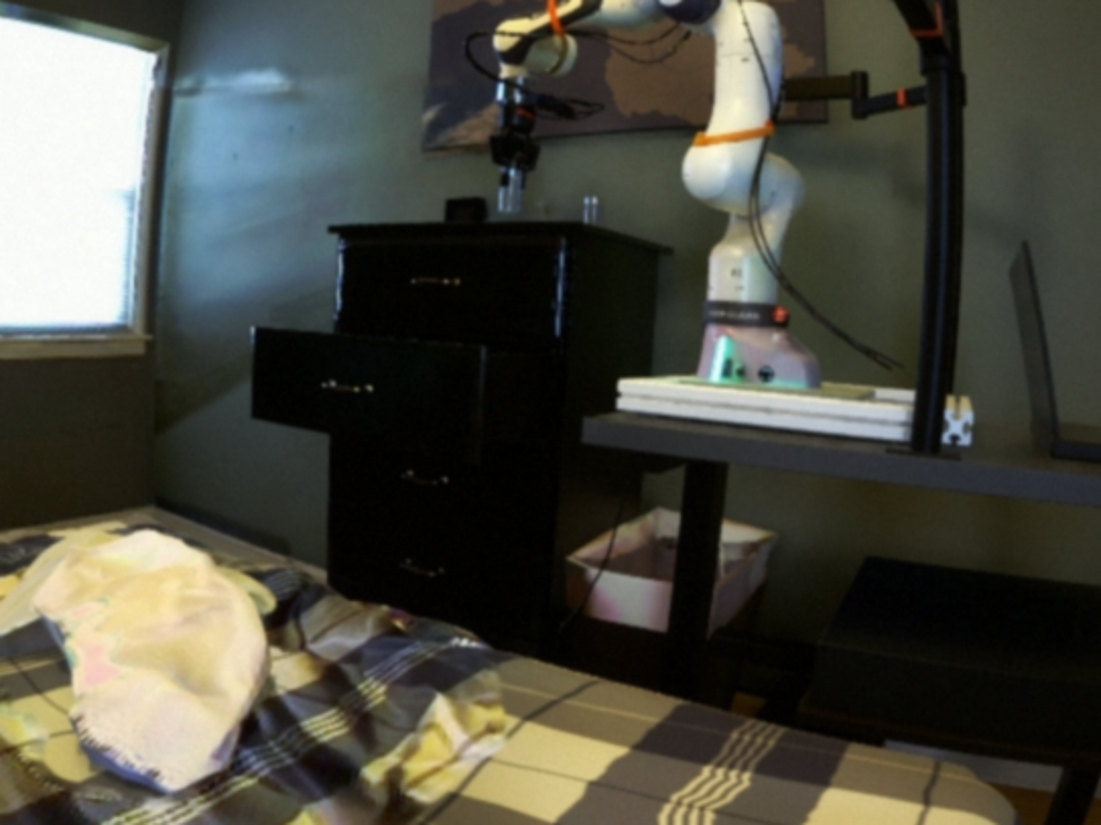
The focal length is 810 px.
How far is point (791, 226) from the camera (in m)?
1.772
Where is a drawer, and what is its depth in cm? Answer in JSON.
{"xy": [445, 376], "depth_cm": 138.7}
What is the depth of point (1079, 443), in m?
0.805
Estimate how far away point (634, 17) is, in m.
1.337
